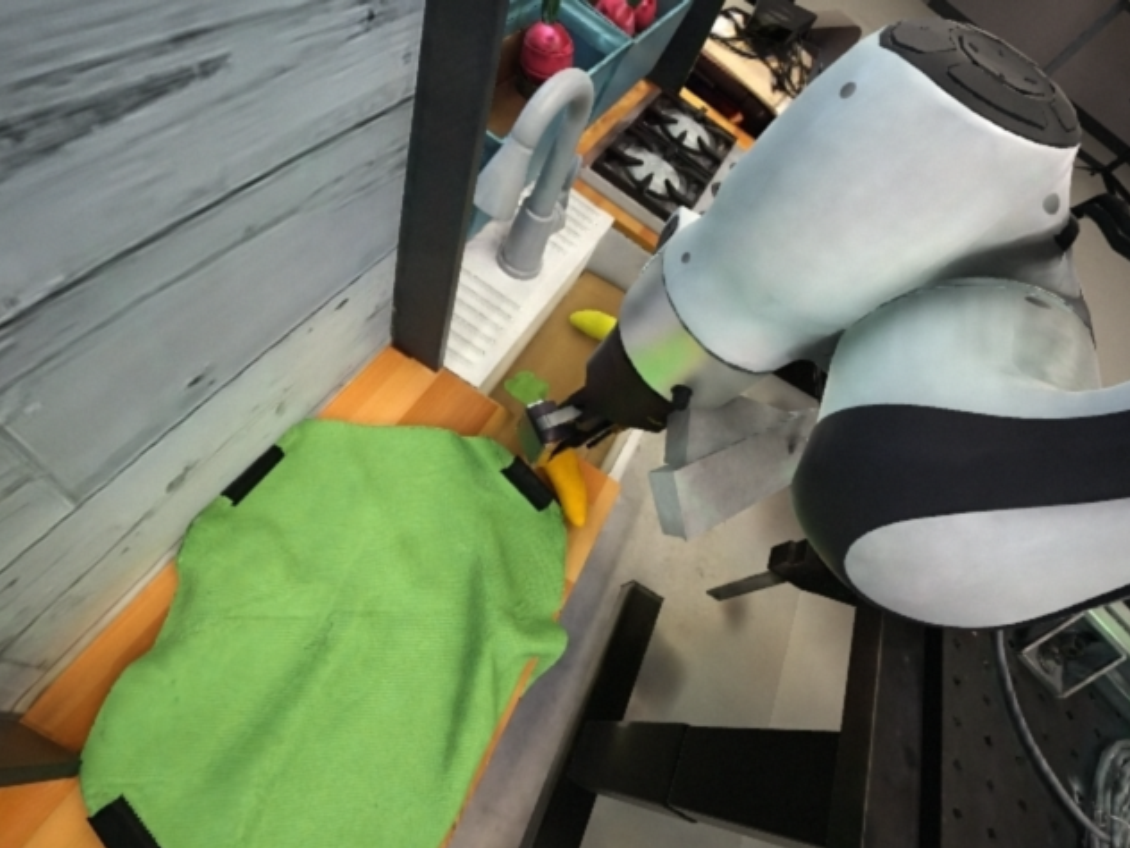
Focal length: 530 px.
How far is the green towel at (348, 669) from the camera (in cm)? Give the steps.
True span ~ 22.2 cm
Edge pixels: (177, 588), (491, 738)
Apparent span = sqrt((491 - 177)**2 + (738 - 588)**2) = 348 px
Distance from the camera = focal length * true span / apparent span = 530 * 22.2 / 348 = 33.8 cm
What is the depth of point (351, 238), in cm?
31.8
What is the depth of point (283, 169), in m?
0.235
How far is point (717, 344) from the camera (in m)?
0.249
